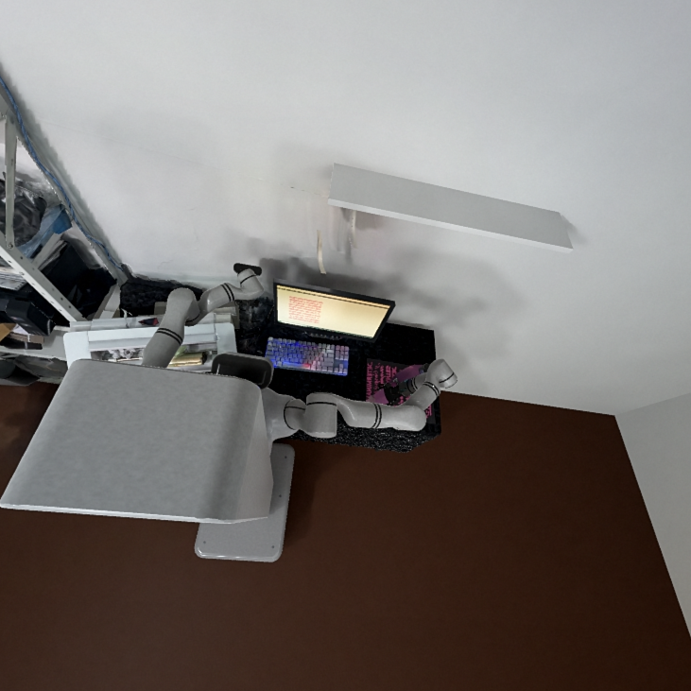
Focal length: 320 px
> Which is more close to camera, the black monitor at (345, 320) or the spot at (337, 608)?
The black monitor at (345, 320) is closest.
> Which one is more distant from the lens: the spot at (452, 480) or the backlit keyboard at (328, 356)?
The spot at (452, 480) sits farther back.
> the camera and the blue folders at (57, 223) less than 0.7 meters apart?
nope
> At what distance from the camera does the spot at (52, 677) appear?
Somewhere near 1.33 meters.
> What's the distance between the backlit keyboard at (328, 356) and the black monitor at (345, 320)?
~0.19 meters
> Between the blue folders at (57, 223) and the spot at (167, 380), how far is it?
approx 1.10 meters
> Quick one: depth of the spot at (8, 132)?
That's 0.83 meters.
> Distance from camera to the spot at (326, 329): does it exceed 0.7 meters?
yep
